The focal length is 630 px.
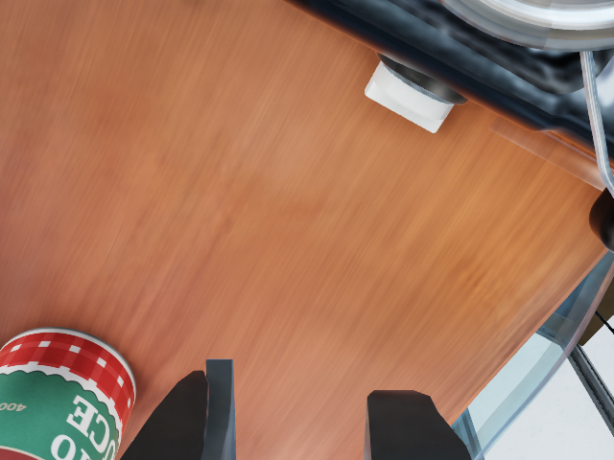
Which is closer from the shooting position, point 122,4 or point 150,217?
point 122,4

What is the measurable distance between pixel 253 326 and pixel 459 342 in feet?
0.296

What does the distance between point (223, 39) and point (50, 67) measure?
0.062 metres

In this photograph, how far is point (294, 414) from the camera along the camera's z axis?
0.295 m

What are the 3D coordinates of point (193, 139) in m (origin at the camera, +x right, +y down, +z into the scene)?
(-0.042, -0.034, 0.234)

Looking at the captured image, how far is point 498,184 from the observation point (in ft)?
0.797

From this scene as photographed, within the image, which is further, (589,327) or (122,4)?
(589,327)

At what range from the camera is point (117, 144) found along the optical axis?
235mm

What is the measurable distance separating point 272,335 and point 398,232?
72mm

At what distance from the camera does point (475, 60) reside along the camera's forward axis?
0.179 metres

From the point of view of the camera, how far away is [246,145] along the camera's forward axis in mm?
235

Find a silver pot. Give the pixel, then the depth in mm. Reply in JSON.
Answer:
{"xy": [601, 149], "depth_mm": 153}

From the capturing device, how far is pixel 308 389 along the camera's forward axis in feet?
0.947

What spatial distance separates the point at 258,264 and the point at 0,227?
0.103 metres

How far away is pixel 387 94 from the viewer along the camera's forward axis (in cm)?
20.6

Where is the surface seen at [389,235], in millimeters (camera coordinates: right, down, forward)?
(33, 2, 253)

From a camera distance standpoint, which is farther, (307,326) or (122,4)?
(307,326)

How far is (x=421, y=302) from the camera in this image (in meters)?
0.267
